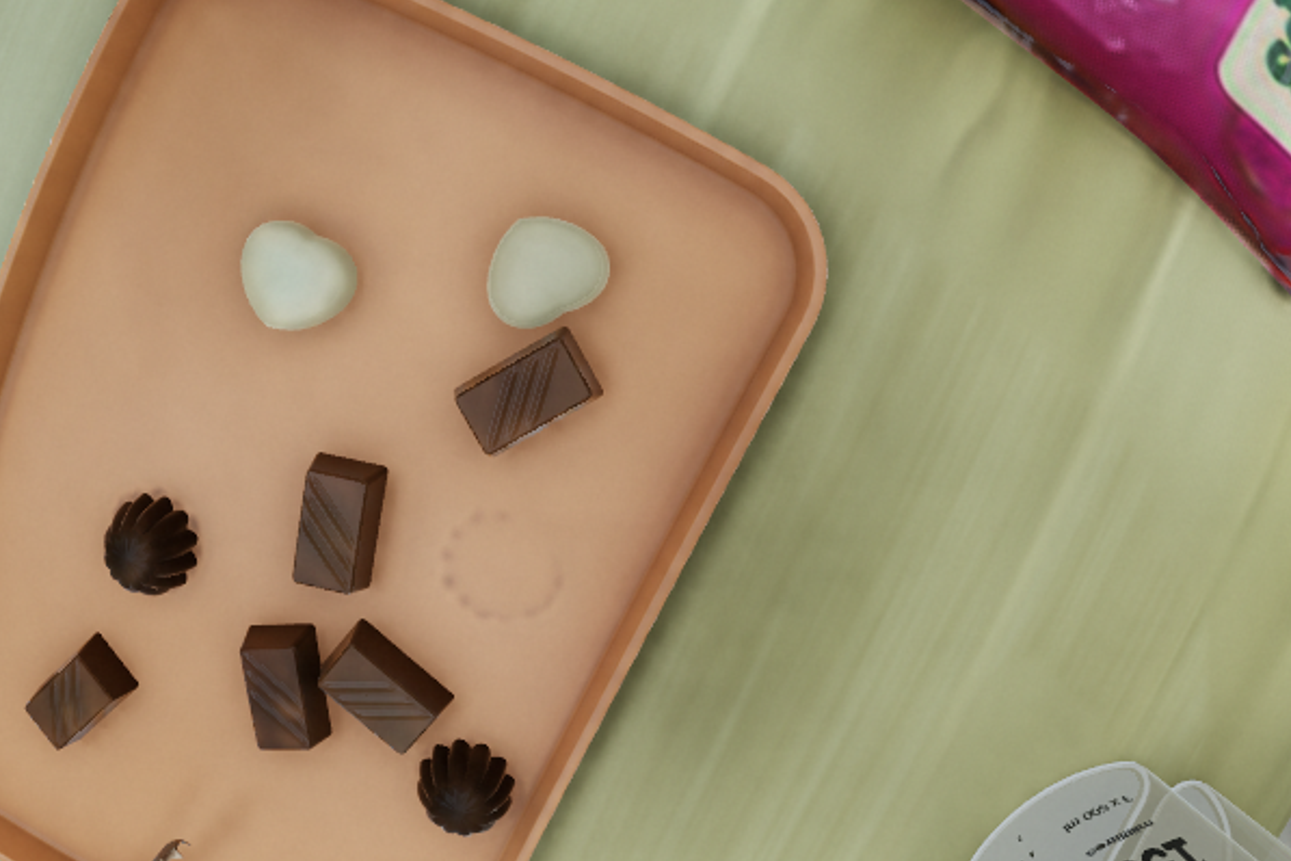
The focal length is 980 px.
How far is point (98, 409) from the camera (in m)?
0.25
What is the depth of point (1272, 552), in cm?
30.9
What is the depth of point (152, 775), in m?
0.28
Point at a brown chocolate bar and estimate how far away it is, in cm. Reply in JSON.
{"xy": [63, 699], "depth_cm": 25.1}
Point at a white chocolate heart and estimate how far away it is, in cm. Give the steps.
Position in the image: (522, 280)
Endpoints: (488, 292), (599, 240)
Span in the image = sqrt((599 - 488)**2 + (292 - 240)**2) = 123 px
Actual span ~ 3.2 cm
Distance from the camera = focal length * actual span / span in the image = 980 * 3.2 / 123 = 25.5 cm
